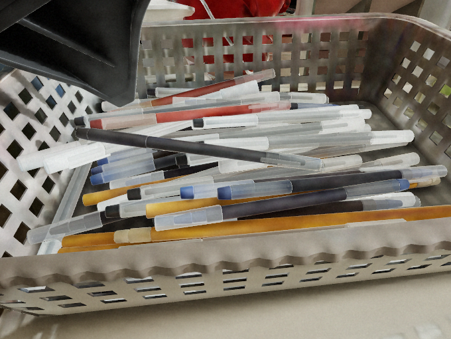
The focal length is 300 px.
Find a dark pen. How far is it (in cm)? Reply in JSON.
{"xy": [312, 197], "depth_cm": 15.7}
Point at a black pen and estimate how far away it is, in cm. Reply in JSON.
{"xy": [272, 158], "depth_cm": 17.0}
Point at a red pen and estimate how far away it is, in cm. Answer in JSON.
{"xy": [169, 115], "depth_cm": 19.8}
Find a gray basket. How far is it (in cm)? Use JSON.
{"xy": [79, 270], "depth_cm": 7.2}
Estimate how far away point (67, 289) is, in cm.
10.0
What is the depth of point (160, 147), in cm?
16.9
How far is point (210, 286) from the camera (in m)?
0.118
